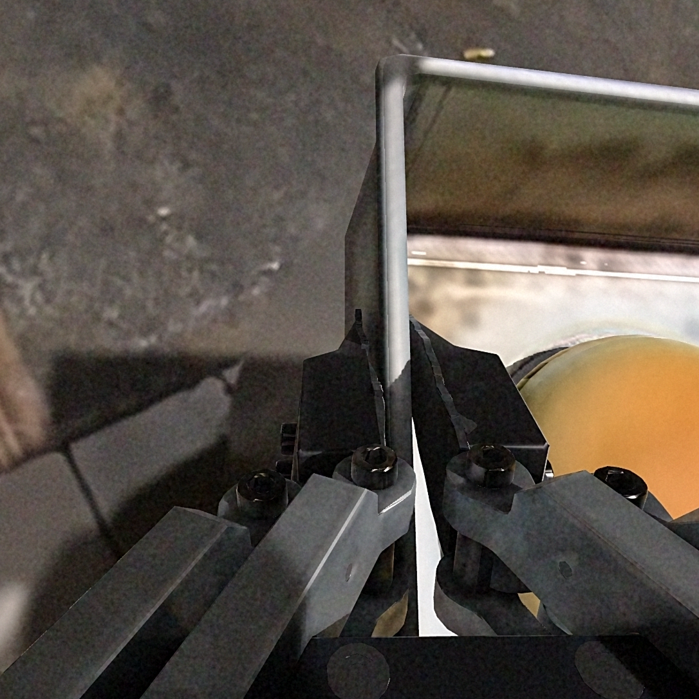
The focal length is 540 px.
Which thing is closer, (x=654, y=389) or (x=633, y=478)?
(x=633, y=478)

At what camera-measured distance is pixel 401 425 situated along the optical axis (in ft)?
0.303

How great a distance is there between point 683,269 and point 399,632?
6.83 inches

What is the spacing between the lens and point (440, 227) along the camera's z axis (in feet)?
0.570

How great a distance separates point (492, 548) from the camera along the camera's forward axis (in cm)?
6.1

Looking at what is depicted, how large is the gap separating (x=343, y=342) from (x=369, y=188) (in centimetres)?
4.7

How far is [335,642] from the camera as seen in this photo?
45mm

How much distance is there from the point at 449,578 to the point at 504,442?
1.9 cm

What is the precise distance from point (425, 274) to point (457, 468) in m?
0.117

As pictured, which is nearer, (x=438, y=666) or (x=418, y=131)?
(x=438, y=666)

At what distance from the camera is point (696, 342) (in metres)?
0.192

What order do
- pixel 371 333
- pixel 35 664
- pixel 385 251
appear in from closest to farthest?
pixel 35 664
pixel 385 251
pixel 371 333

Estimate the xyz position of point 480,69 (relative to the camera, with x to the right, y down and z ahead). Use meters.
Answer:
(0.027, -0.057, 0.112)

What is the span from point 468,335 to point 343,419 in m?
0.106

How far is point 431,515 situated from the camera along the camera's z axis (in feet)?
0.522

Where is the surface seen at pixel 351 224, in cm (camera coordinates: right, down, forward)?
(0.0, -3.7, 16.0)

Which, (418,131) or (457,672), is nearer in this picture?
(457,672)

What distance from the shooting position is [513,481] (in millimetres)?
64

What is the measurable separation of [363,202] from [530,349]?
7.6 centimetres

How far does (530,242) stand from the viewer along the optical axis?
18.5cm

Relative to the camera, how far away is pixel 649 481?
13.7 cm

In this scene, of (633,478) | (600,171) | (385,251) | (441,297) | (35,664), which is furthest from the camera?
(441,297)

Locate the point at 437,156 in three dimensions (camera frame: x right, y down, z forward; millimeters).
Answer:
(22, -48, 137)
